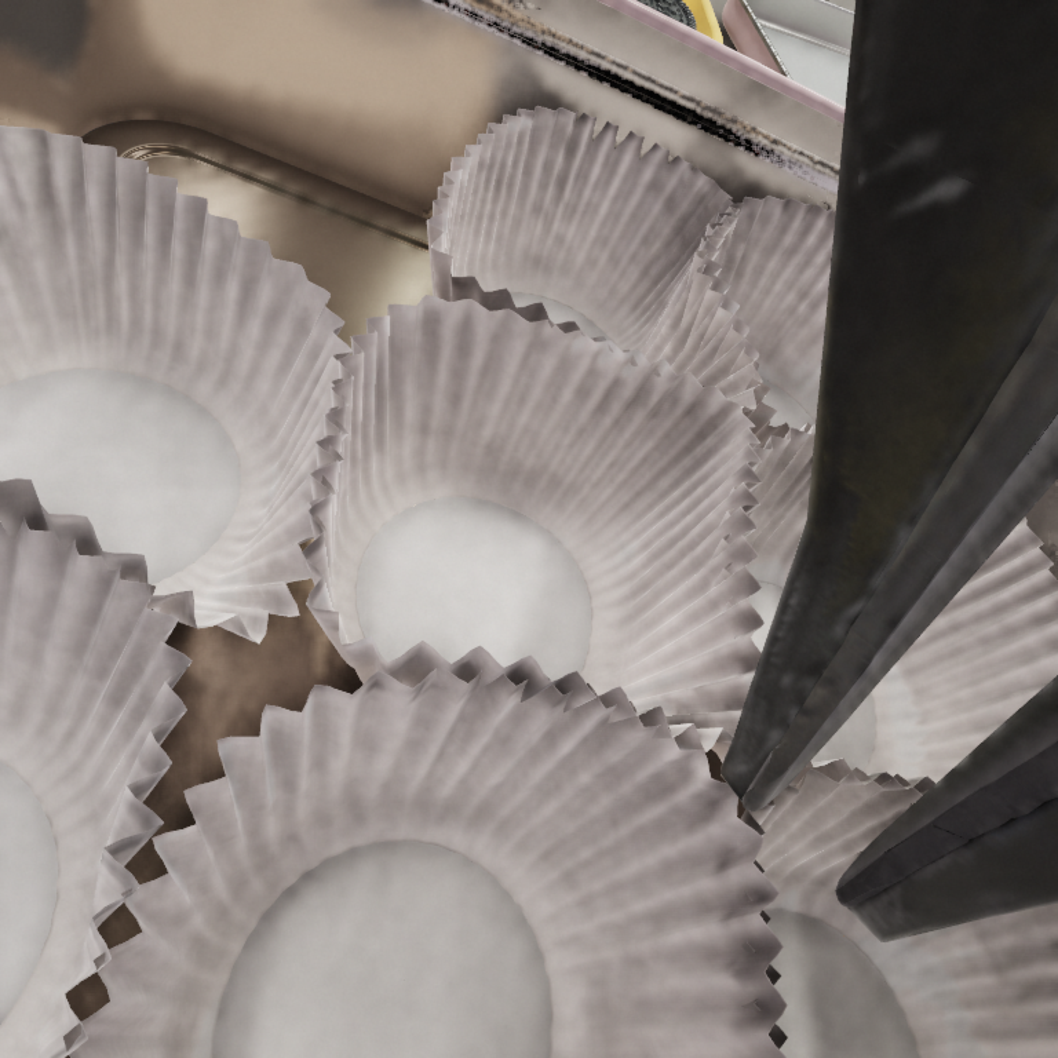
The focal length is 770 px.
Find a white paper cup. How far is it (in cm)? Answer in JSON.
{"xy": [539, 595], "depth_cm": 12.9}
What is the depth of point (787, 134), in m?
0.147
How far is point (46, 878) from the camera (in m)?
0.086
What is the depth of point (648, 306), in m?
0.168
